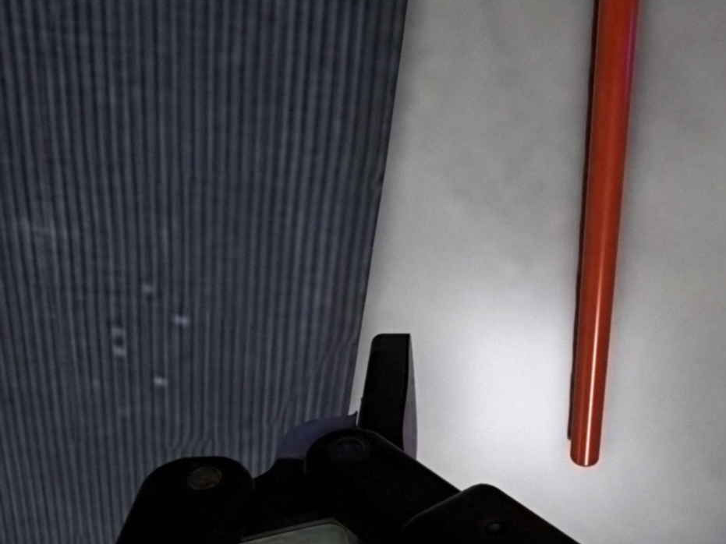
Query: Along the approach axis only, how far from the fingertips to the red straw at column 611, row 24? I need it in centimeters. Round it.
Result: about 4 cm
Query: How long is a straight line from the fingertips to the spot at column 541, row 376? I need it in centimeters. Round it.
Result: about 8 cm
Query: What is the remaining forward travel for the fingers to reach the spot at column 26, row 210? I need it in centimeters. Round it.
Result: about 5 cm
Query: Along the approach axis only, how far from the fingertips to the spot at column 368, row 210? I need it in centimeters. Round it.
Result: about 5 cm
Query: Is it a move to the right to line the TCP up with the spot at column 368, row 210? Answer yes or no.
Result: no
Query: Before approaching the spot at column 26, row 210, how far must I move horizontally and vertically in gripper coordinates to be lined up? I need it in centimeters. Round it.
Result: left by 14 cm and up by 1 cm
